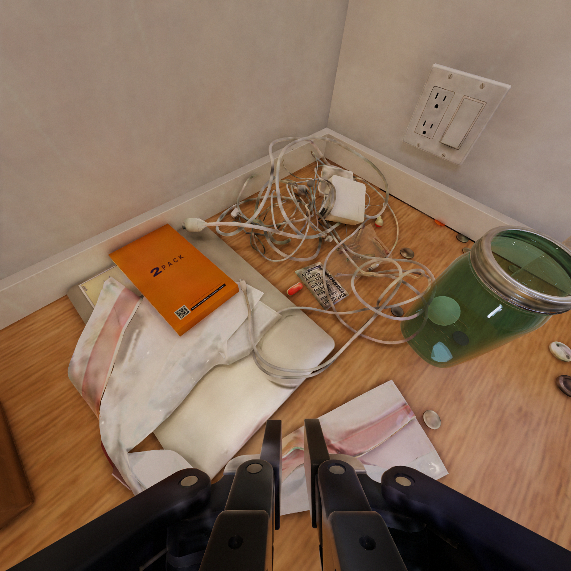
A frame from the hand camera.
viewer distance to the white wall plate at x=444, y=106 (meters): 0.391
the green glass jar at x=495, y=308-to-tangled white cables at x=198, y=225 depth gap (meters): 0.159
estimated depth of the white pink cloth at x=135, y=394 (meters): 0.273
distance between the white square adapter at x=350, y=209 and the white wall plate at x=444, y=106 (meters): 0.201
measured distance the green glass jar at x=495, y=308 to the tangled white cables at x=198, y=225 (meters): 0.371
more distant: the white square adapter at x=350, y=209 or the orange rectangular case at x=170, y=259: white square adapter
